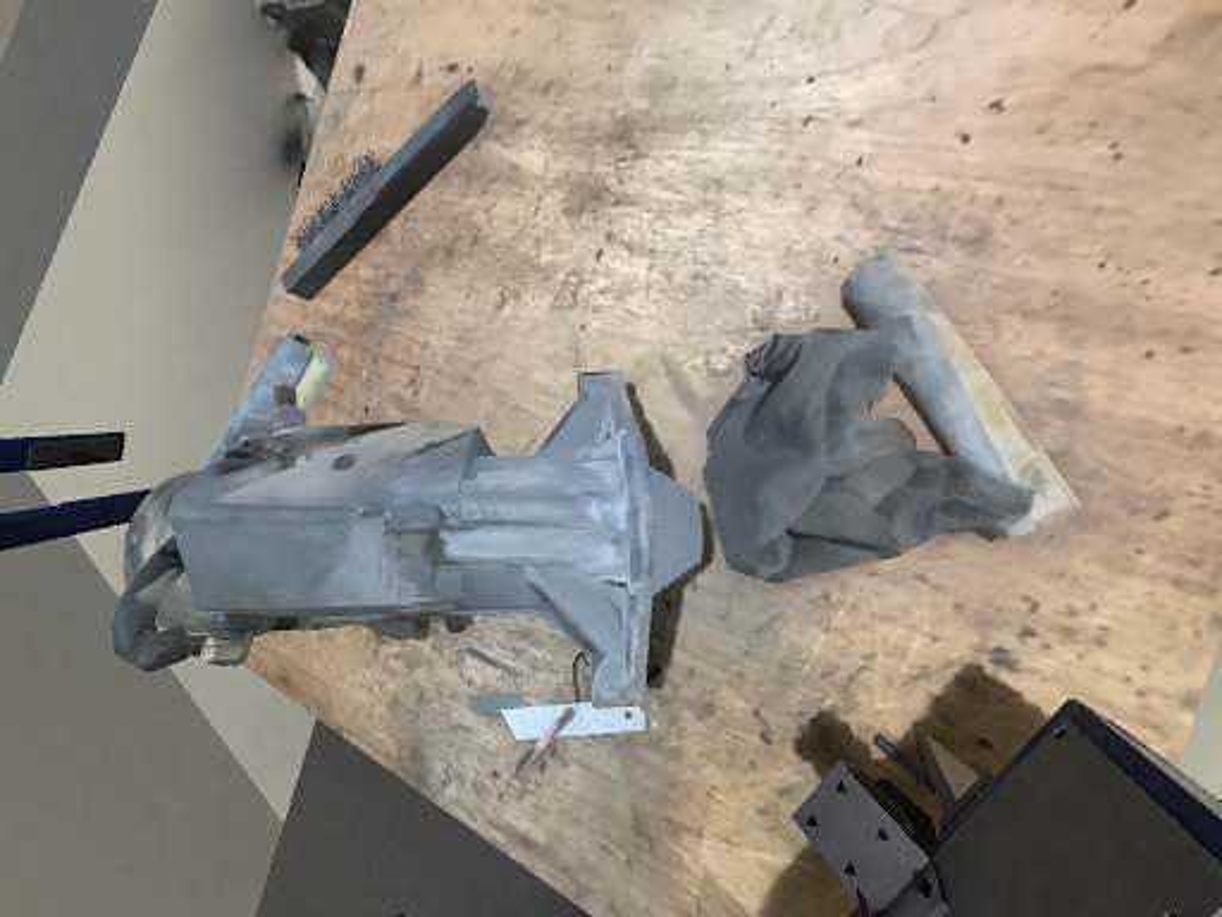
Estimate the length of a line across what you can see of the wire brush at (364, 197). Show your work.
Actual span ≈ 22.2 cm
Edge pixels: (281, 281), (479, 83)
Span in the image = √((479 - 281)² + (281 - 83)²) = 280 px
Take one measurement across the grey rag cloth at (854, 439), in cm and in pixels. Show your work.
Actual span ≈ 12.1 cm
Edge pixels: (833, 327), (878, 561)
Span in the image = √((878 - 833)² + (561 - 327)²) = 238 px
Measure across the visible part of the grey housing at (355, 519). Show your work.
Actual span ≈ 30.2 cm
Edge pixels: (141, 502), (701, 547)
Span in the image = √((701 - 141)² + (547 - 502)²) = 562 px
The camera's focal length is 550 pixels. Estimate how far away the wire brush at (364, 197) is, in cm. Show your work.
Depth = focal length × actual span / span in the image = 550 × 22.2 / 280 = 43.6 cm
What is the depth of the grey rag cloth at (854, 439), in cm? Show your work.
Depth = focal length × actual span / span in the image = 550 × 12.1 / 238 = 28.0 cm
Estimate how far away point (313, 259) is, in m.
0.437
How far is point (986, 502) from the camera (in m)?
0.243
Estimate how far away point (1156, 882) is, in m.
0.102
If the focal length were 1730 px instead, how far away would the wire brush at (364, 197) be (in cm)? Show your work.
Depth = focal length × actual span / span in the image = 1730 × 22.2 / 280 = 137.2 cm
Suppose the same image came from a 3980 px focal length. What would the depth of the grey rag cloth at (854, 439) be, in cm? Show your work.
Depth = focal length × actual span / span in the image = 3980 × 12.1 / 238 = 202.3 cm
